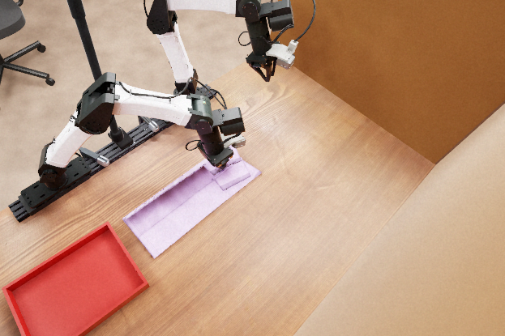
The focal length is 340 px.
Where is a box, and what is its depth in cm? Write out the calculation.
Position in the image: (76, 303)
Edge pixels: (48, 258), (93, 328)
Size in the image = √((93 - 48)² + (328 - 258)²) = 83 px
Real size ≈ 22.0 cm
Depth = focal length × real size / size in the image = 340 × 22.0 / 83 = 90.1 cm
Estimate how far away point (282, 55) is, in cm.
94.3
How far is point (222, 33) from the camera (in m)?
2.725
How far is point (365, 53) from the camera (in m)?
1.165
